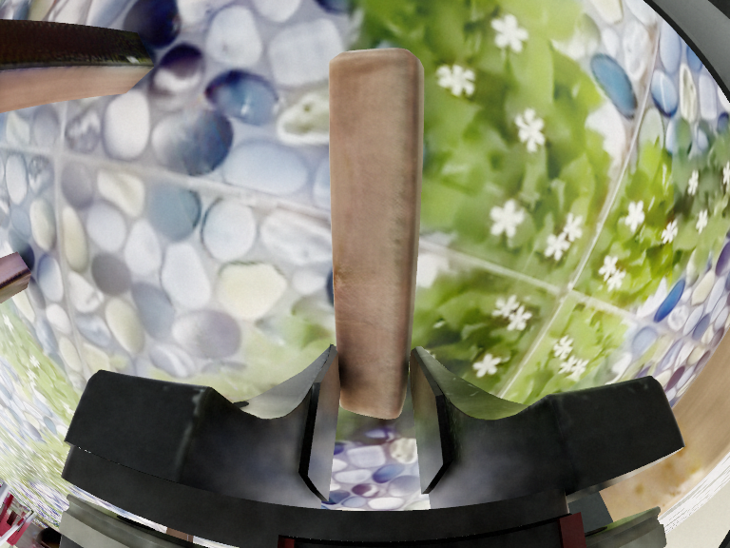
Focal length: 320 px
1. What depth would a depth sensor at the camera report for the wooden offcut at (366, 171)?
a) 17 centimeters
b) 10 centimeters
b)
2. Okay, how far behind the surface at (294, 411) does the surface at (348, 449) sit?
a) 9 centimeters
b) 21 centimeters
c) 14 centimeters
b)
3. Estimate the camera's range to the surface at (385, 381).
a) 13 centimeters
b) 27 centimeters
a)
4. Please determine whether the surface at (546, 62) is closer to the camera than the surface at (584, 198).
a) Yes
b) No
a)
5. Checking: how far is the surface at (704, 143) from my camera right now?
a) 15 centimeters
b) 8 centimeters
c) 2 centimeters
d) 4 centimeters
a)
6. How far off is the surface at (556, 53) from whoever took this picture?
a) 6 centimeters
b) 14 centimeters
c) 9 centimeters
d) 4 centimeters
b)
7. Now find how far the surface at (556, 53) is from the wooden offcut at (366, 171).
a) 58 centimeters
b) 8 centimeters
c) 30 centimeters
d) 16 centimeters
d)
